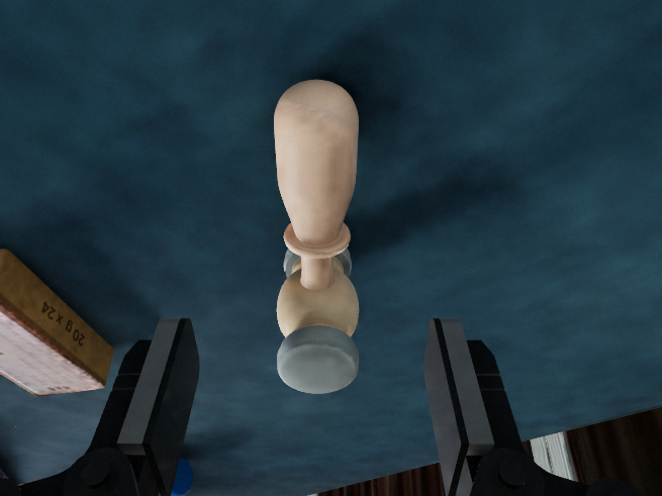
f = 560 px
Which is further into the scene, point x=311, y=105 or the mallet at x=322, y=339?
The mallet at x=322, y=339.
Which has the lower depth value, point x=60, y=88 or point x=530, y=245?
Point x=60, y=88.
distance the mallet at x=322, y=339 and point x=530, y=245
125 mm.
